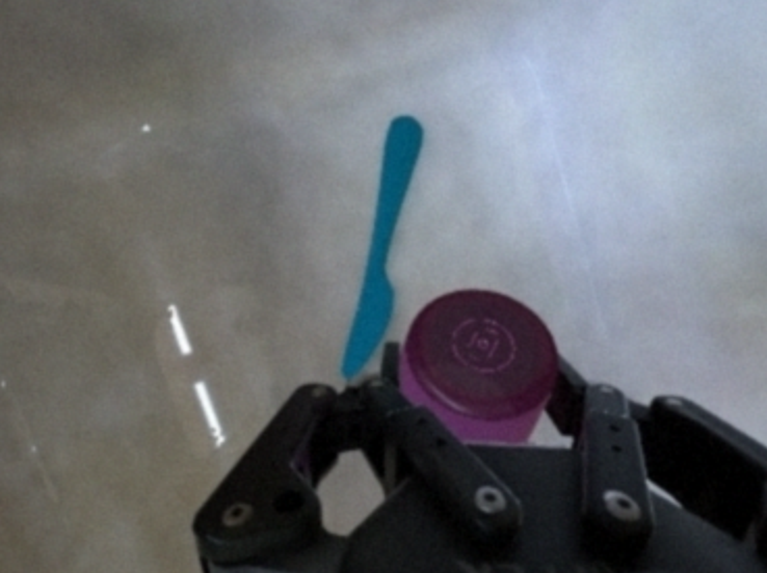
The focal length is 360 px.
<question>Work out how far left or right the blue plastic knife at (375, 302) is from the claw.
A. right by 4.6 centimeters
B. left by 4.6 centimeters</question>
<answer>B. left by 4.6 centimeters</answer>
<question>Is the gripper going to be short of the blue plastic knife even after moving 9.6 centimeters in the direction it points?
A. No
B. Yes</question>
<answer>A. No</answer>
